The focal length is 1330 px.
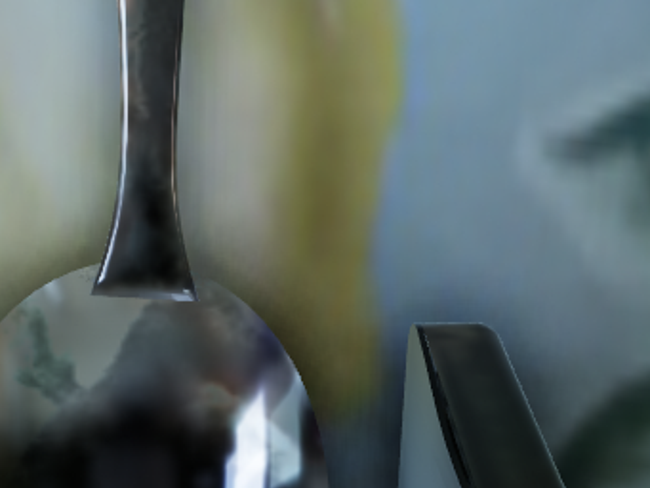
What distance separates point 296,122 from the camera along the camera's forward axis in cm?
11.8

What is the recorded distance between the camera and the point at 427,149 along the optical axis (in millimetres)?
119

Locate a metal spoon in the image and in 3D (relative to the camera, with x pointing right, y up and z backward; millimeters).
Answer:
(138, 475), at (-16, -20, -113)

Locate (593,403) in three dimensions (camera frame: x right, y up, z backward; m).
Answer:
(0.023, -0.014, -0.120)

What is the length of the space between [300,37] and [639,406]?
1.73 inches

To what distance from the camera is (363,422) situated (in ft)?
0.39

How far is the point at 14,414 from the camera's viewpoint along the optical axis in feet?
0.36

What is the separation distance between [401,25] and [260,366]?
0.03 meters

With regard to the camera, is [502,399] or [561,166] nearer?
[502,399]

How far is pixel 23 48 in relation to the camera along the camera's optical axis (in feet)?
0.38

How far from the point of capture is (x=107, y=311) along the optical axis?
109 millimetres

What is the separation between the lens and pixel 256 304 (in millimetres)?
117

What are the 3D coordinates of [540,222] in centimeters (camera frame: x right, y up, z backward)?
(1.9, 0.2, -12.0)

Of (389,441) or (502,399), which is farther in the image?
(389,441)

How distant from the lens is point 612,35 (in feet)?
0.40

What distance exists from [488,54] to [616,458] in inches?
1.46
